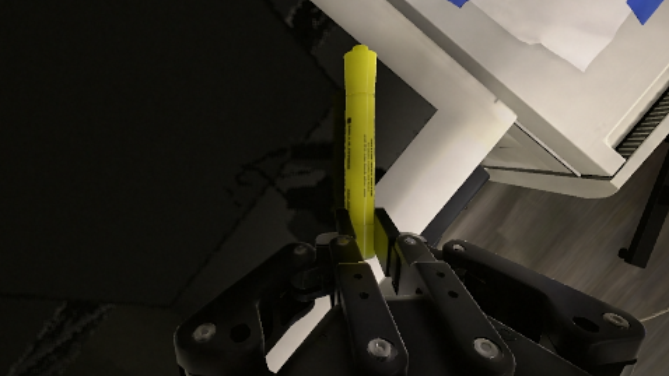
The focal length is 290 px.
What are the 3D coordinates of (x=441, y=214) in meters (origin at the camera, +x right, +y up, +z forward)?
(0.153, -0.036, 0.430)

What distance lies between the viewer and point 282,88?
0.215m

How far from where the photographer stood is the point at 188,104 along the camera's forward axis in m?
0.211

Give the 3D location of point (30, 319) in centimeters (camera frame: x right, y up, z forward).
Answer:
(-24.5, -10.5, 22.4)

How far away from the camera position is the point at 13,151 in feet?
0.678

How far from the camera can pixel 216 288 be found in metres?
0.231

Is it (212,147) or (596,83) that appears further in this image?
(596,83)

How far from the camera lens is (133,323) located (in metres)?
0.230

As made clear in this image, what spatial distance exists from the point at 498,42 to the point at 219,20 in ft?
0.739

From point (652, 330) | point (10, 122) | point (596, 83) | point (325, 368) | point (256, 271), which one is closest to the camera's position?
point (325, 368)

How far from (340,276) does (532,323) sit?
75 mm

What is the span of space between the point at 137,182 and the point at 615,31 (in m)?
0.402

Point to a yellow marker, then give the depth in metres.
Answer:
(356, 148), 0.157 metres

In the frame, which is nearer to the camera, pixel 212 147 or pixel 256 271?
pixel 256 271

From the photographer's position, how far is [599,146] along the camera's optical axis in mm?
255

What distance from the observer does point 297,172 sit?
22.4 centimetres

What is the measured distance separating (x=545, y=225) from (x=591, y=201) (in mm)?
222

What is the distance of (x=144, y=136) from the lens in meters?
0.212
